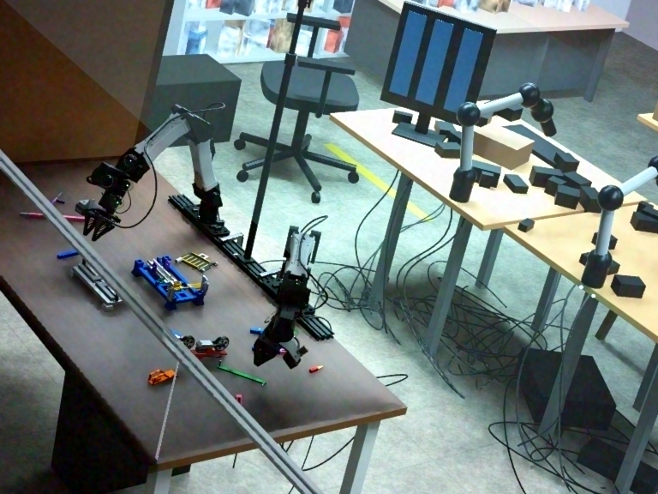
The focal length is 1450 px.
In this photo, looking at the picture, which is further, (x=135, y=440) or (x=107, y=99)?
(x=107, y=99)

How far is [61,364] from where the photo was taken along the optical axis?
3.915m

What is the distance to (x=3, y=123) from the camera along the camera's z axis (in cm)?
476.7

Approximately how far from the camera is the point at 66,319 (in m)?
4.083

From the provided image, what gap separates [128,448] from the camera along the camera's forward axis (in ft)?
11.969

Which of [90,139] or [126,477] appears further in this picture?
[90,139]

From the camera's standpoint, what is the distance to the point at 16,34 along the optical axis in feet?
15.137

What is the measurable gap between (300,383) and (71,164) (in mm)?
1385

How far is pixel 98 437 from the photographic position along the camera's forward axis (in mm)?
4472

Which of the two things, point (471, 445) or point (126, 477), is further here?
point (471, 445)

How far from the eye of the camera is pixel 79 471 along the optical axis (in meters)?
4.520

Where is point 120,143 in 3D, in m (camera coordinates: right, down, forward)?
(-0.729, -0.361, 5.066)

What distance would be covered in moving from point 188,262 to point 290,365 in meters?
0.724

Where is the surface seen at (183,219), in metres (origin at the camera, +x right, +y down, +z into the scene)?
(-0.478, -0.089, 4.773)

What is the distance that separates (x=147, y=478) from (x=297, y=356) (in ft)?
1.741

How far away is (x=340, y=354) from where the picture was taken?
166.60 inches

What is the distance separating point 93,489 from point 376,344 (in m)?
1.591
